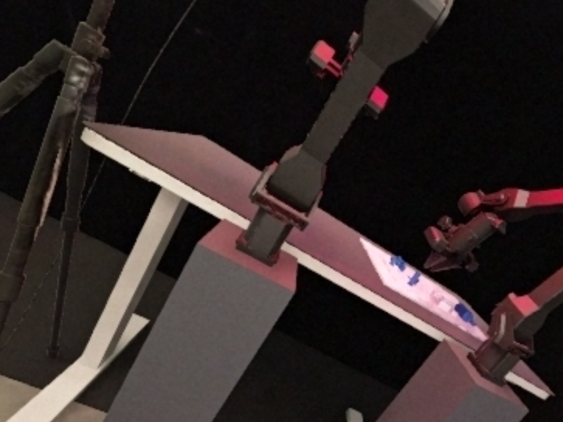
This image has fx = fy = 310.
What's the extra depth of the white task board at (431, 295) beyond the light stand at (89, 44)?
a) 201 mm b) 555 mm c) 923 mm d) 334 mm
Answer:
a
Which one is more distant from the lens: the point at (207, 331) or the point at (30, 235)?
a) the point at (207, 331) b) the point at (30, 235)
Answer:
b
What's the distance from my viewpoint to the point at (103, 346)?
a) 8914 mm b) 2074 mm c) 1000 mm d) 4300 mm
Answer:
c
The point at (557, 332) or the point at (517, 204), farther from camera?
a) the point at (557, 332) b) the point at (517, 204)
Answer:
a
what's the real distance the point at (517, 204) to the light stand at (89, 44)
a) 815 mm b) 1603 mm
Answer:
a
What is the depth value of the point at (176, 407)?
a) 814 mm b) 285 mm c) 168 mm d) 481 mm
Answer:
d
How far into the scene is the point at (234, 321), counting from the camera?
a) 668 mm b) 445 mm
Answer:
b
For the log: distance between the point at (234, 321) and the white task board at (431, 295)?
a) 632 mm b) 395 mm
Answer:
a
